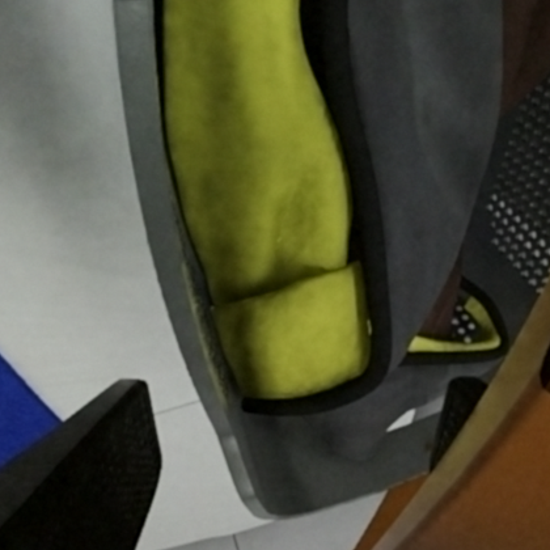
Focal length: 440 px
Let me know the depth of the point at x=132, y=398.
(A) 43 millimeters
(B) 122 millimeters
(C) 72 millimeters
(C) 72 millimeters

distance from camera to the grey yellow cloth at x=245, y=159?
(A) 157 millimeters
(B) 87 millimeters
(A) 157 millimeters

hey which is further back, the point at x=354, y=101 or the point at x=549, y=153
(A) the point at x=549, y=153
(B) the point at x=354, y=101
(A) the point at x=549, y=153

